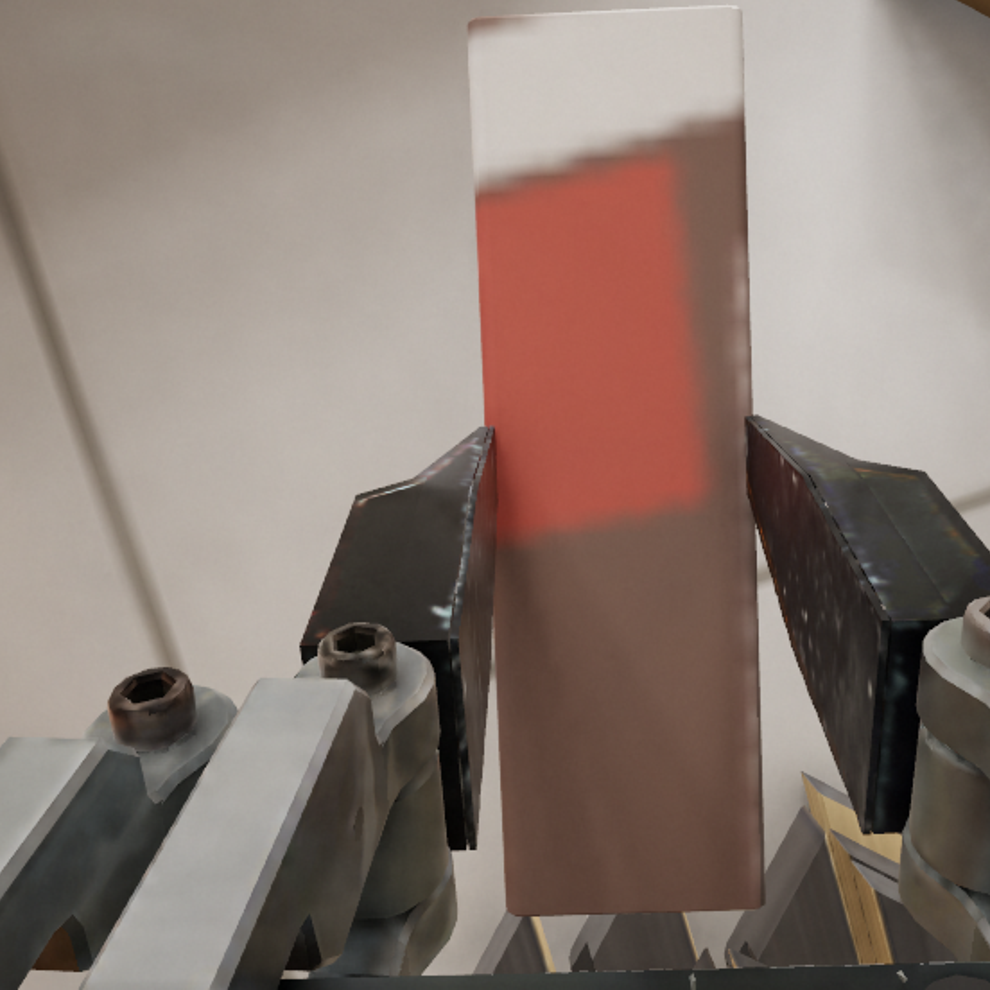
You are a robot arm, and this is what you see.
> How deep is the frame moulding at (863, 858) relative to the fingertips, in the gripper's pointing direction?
Around 0.040 m forward.
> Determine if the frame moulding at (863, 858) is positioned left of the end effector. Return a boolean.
False
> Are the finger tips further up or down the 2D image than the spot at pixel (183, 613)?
The finger tips are further up in the 2D image.
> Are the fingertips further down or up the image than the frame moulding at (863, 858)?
The fingertips are further up in the image.
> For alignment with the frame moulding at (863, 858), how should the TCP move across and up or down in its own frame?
Move 0.056 m right and 0.111 m down.
